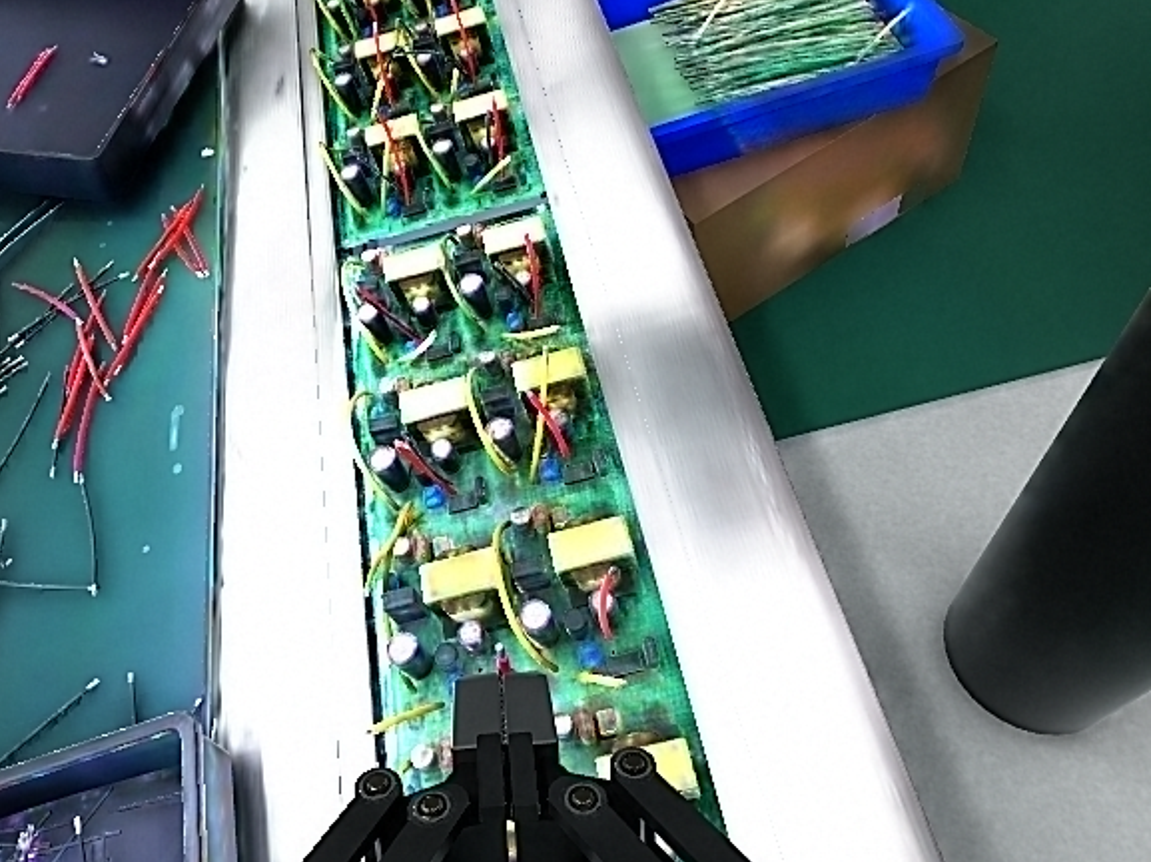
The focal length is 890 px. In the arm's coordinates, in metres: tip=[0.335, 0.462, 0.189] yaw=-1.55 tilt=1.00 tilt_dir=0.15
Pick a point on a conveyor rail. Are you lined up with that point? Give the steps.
Conveyor rail: at (665, 400)
Where the gripper would land, going straight down: (577, 769)
Error right in the image ~ 0.045 m
Error up in the image ~ 0.113 m
Image right, in the arm's axes = (cos(yaw), sin(yaw)) = (cos(-1.55), sin(-1.55)) = (0.021, -1.000)
Image up, in the arm's axes = (-sin(yaw), cos(yaw)) = (1.000, 0.021)
Move = error right * image right + error up * image up = 0.045 * (0.021, -1.000) + 0.113 * (1.000, 0.021) = (0.114, -0.043) m
Target = tip + move = (0.335, 0.462) + (0.114, -0.043) = (0.449, 0.419) m
Distance to move = sqrt(0.114**2 + (-0.043)**2) = 0.122 m
Lined up (within 0.02 m)? 0.122 >= 0.02, so no
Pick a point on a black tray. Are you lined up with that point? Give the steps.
Black tray: at (80, 136)
Where the gripper would land, going straight down: (577, 769)
Error right in the image ~ -0.201 m
Error up in the image ~ 0.293 m
Image right, in the arm's axes = (cos(yaw), sin(yaw)) = (cos(-1.55), sin(-1.55)) = (0.021, -1.000)
Image up, in the arm's axes = (-sin(yaw), cos(yaw)) = (1.000, 0.021)
Move = error right * image right + error up * image up = -0.201 * (0.021, -1.000) + 0.293 * (1.000, 0.021) = (0.289, 0.207) m
Target = tip + move = (0.335, 0.462) + (0.289, 0.207) = (0.624, 0.669) m
Distance to move = sqrt(0.289**2 + 0.207**2) = 0.355 m
Lined up (within 0.02 m)? 0.355 >= 0.02, so no
